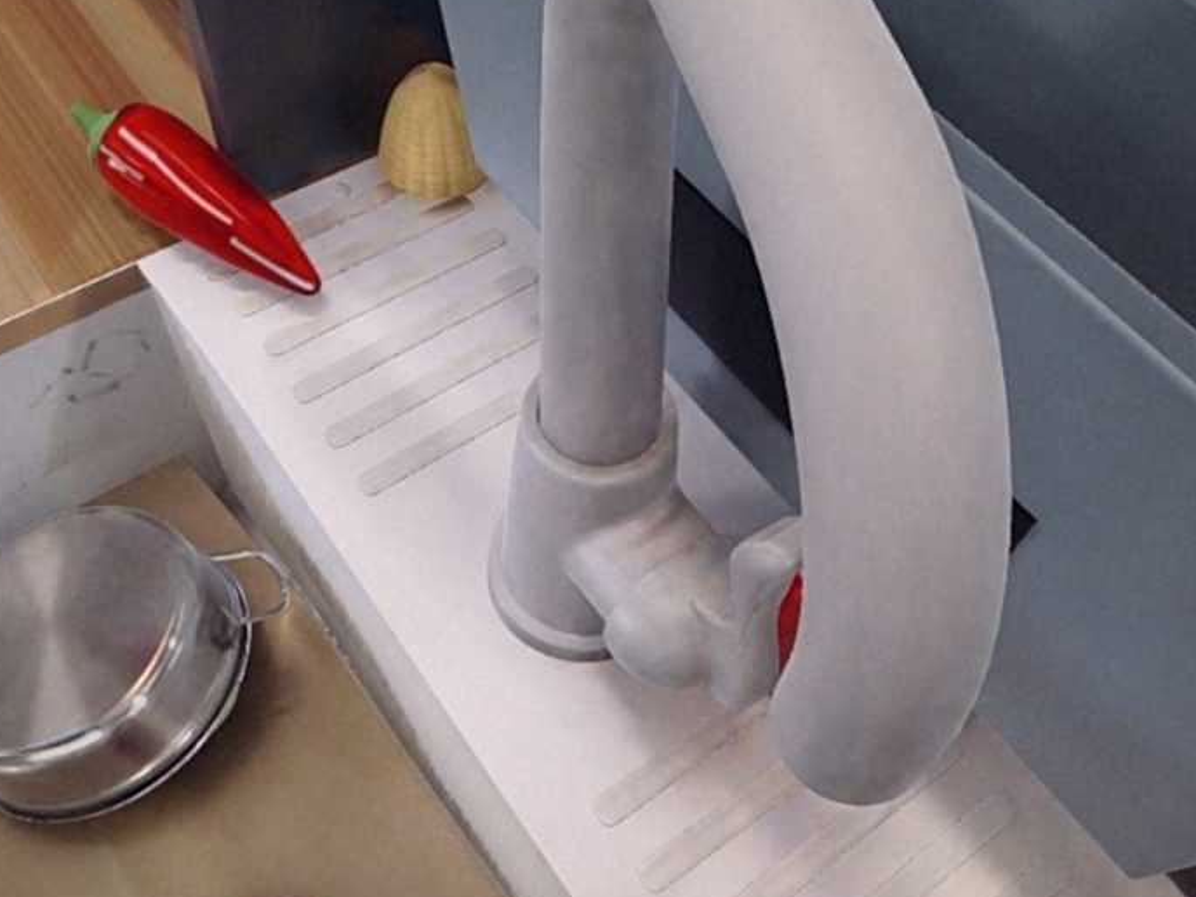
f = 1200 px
Prompt: is the red chili pepper near x=174, y=186 over 40 millimetres wide
Response: Nope.

Prompt: How far off is the silver metal pot near x=110, y=703 from the tap spout near x=859, y=252?
Response: Roughly 305 millimetres.

